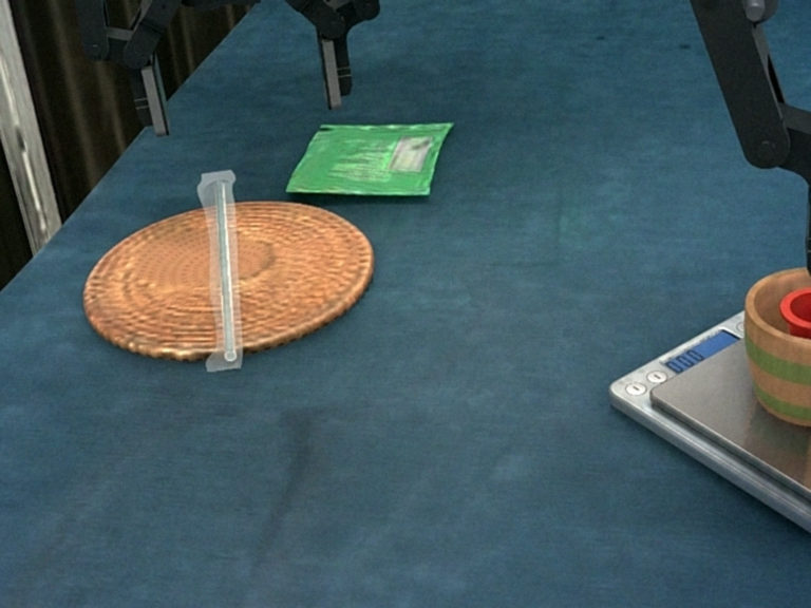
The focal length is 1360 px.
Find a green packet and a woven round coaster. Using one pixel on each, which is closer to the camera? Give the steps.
Green packet: pixel (343, 160), depth ≈ 83.3 cm
Woven round coaster: pixel (326, 255), depth ≈ 73.9 cm
Compare the depths: 73.9 < 83.3
Closer to the camera: woven round coaster
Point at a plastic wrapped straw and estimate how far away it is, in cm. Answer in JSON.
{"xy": [230, 326], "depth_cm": 67.6}
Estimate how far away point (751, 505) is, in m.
0.55
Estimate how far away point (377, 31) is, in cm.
102.9
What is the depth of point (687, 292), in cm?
68.6
